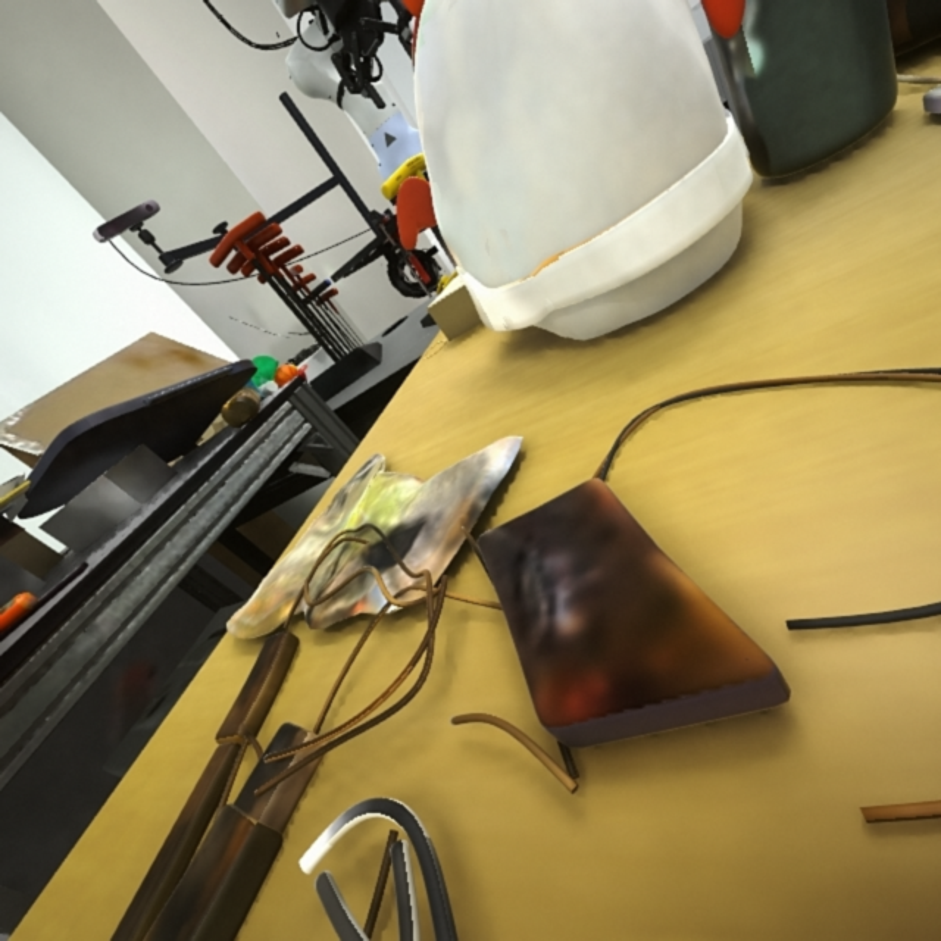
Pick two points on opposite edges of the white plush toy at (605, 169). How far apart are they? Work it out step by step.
Actual size: about 17.6 cm
Edge pixels: (426, 169), (751, 169)
Apparent size = 751 - 426 = 325 px
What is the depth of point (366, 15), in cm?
72.0
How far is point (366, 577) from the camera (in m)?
0.215
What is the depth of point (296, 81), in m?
1.115
